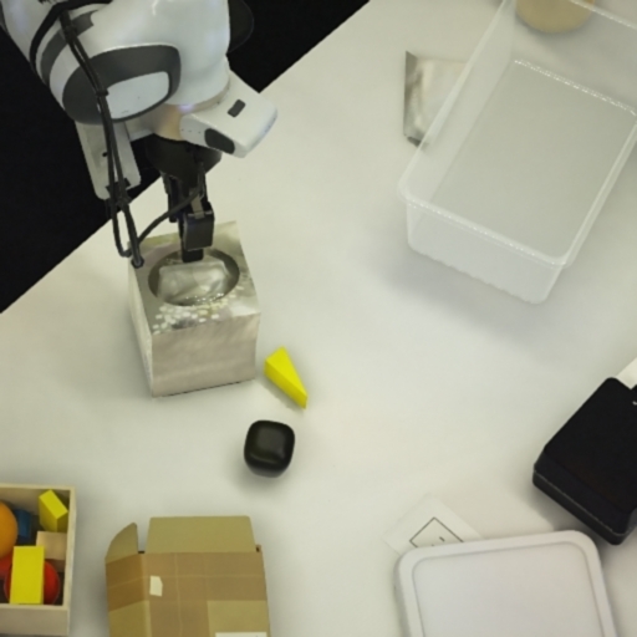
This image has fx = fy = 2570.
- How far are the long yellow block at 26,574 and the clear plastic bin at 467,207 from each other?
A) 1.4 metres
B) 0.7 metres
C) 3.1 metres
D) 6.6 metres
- B) 0.7 metres
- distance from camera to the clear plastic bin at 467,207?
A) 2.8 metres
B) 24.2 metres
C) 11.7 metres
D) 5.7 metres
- A) 2.8 metres
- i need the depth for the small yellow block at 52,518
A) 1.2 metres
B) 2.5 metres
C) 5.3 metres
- B) 2.5 metres
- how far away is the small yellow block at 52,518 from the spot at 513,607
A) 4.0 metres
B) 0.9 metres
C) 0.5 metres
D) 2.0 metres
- C) 0.5 metres
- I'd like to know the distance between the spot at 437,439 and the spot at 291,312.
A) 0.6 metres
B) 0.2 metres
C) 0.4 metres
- B) 0.2 metres
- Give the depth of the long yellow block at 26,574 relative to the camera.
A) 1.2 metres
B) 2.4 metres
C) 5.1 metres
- B) 2.4 metres
